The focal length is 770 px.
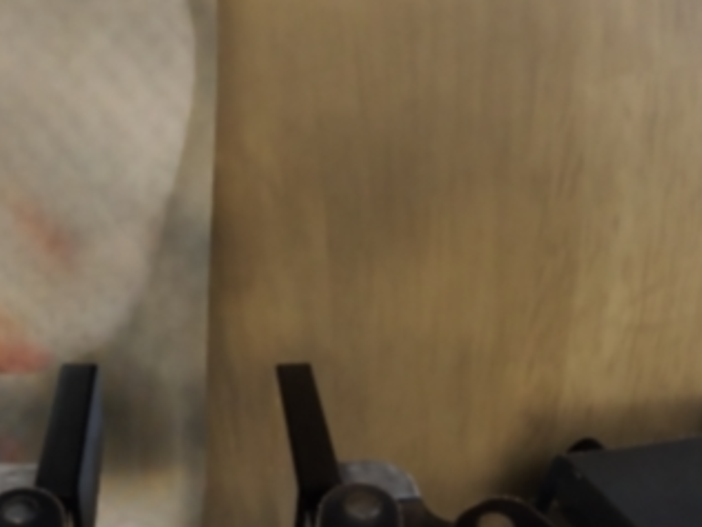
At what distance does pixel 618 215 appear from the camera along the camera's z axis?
18.3cm

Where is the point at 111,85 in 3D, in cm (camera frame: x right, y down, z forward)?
(-4.0, -3.0, 12.3)

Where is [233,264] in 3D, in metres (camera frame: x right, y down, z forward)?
(-0.023, 0.000, 0.151)

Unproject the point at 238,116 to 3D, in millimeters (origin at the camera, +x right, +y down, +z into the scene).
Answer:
(-21, -27, 139)

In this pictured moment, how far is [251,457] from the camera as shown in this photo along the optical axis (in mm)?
174

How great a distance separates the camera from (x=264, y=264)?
15.4 centimetres

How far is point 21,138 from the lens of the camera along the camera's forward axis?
4.75 inches

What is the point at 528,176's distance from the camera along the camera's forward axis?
16.8 centimetres

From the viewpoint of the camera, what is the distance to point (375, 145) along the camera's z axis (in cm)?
15.1

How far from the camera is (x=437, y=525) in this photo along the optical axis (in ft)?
0.362

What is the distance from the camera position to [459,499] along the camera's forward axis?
0.207m

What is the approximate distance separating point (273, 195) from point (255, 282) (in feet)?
0.061

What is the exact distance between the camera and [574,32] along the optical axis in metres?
0.157

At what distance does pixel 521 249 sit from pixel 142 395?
0.091m
